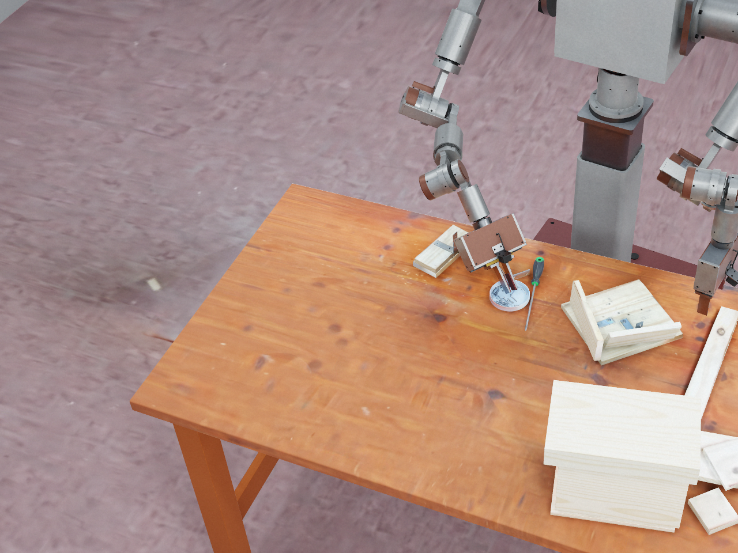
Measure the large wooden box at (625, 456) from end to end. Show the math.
Real size ≈ 28.0 cm
Endpoints: (544, 447), (700, 466)
Size in the image = sqrt((700 - 544)^2 + (466 - 447)^2) = 157 px
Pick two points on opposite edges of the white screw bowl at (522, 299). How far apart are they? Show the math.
Real size ≈ 9.6 cm
Endpoints: (489, 295), (529, 295)
Size in the image = 529 - 489 = 40 px
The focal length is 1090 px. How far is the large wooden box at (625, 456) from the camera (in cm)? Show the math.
Depth = focal length * real size / size in the image = 1090 * 28.0 / 157 = 194.4 cm
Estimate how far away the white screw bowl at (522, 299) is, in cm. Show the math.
Depth = focal length * real size / size in the image = 1090 * 9.6 / 40 = 261.6 cm
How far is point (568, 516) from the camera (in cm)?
216.2
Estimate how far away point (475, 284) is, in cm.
265.3
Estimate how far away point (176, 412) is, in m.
2.43
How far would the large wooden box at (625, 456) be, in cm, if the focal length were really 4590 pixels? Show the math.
Depth = focal length * real size / size in the image = 4590 * 28.0 / 157 = 818.6 cm
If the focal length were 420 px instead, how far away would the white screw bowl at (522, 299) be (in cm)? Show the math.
Depth = focal length * real size / size in the image = 420 * 9.6 / 40 = 100.8 cm
